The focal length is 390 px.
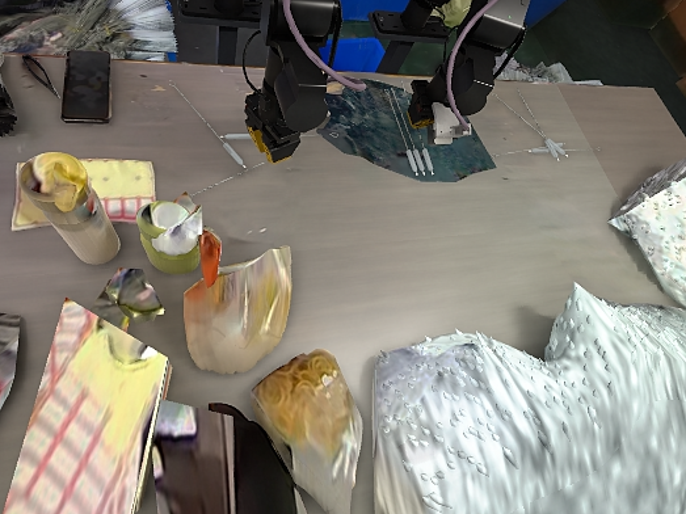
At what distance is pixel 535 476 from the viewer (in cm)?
54.1

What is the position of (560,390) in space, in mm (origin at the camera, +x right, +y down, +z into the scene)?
(313, 194, 598)

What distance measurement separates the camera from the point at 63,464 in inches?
15.19

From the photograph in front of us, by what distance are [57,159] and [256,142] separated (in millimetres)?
307

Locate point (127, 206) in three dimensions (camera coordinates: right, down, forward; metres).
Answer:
(-0.352, -0.082, 0.593)

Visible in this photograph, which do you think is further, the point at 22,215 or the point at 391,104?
the point at 391,104

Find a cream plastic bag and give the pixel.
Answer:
(257, 319)

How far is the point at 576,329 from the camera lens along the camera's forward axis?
0.66 meters

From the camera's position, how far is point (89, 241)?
1.572 ft

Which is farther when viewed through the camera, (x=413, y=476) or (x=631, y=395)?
(x=631, y=395)

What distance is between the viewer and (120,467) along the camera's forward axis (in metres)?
0.40

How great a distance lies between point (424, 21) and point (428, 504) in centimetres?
100.7

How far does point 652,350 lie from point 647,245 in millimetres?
353

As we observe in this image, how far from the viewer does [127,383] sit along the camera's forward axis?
1.419 ft

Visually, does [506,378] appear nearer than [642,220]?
Yes

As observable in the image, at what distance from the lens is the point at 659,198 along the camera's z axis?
34.95 inches

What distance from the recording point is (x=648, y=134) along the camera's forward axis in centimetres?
117.4

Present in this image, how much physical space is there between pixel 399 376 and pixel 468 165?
0.52 metres
